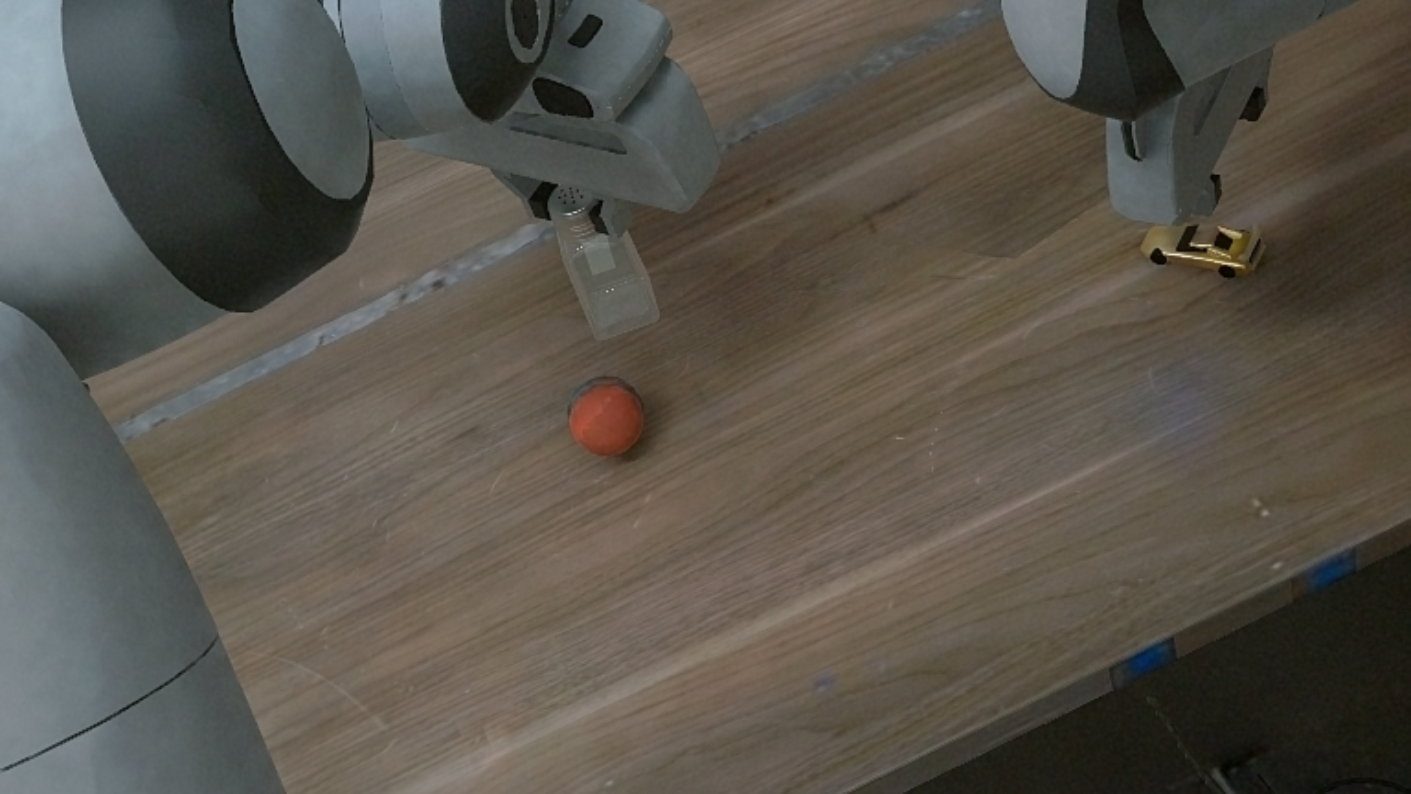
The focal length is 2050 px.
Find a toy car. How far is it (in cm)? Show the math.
Pixel: (1207, 250)
Edges: (1141, 250), (1263, 250)
Apparent size = 1263 - 1141 = 122 px
Physical size ≈ 6.7 cm
Depth = focal length · physical size / apparent size = 2050 · 6.7 / 122 = 112.6 cm
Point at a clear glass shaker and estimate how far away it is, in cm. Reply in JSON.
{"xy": [612, 306], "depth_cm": 117.5}
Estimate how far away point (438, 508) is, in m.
1.189
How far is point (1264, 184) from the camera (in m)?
1.180
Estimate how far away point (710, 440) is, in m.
1.168
